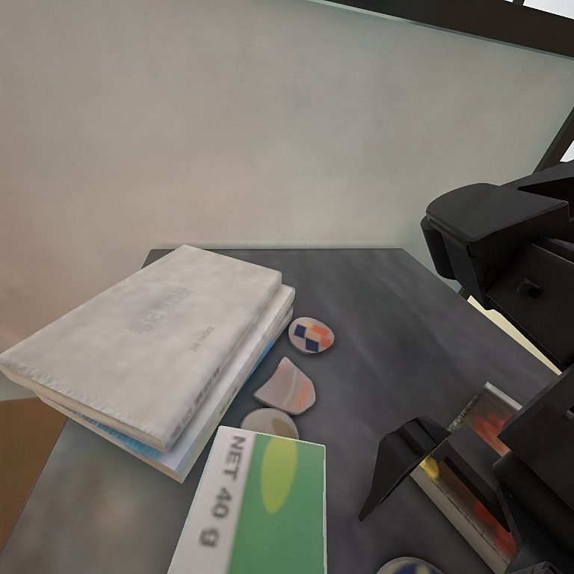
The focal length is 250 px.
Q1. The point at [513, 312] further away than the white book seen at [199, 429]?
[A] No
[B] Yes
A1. B

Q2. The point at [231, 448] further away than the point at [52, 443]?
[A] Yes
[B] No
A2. B

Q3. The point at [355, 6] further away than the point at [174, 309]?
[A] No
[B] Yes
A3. B

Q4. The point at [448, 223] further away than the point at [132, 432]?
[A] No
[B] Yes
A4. B

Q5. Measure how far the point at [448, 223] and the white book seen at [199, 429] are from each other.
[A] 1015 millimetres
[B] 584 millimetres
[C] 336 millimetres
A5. C

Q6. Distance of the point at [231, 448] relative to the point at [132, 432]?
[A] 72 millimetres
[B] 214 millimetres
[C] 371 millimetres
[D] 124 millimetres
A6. A

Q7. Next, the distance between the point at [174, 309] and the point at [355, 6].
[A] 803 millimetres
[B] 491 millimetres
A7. B

